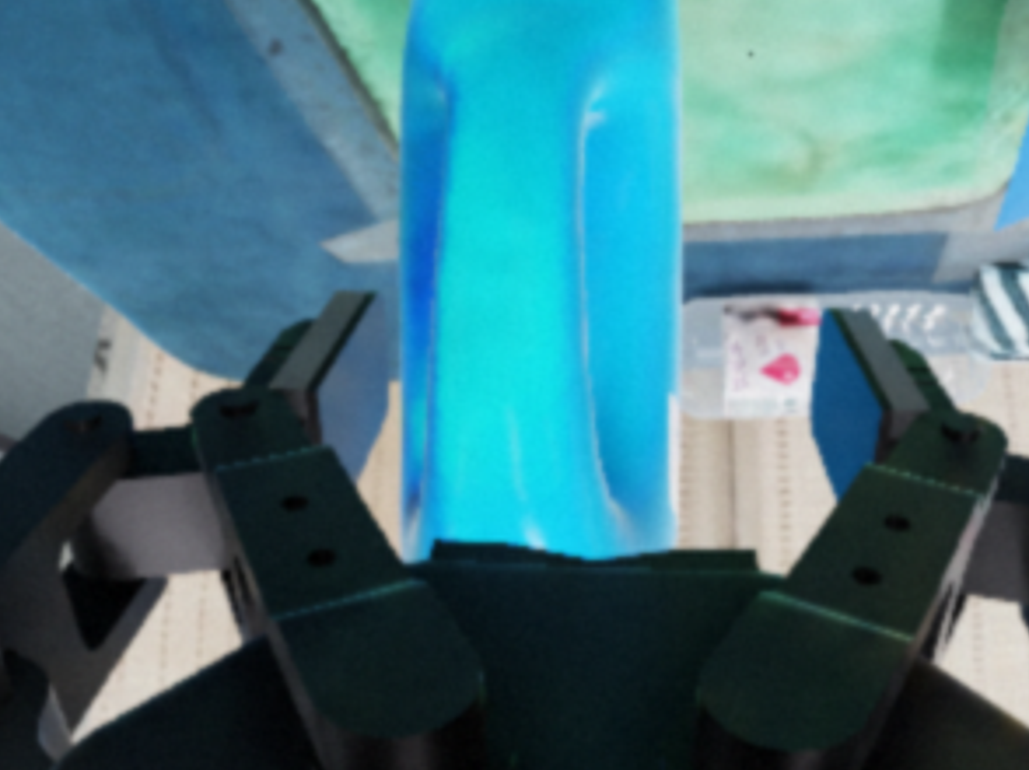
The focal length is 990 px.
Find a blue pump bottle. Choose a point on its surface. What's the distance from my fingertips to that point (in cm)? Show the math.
Where the fingertips would meet: at (601, 355), depth ≈ 15.7 cm
Blue pump bottle: at (593, 474), depth ≈ 18.1 cm
Ahead = object depth - fingertip depth = 18.1 - 15.7 = 2.4 cm
Right of the fingertips ≈ -0.2 cm
Down from the fingertips ≈ 2.4 cm
Distance = √(ahead² + right² + down²) = √(2.4² + (-0.2)² + 2.4²) = 3.4 cm
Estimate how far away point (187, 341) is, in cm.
64.5
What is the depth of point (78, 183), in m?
0.446
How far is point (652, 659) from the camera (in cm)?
7.6
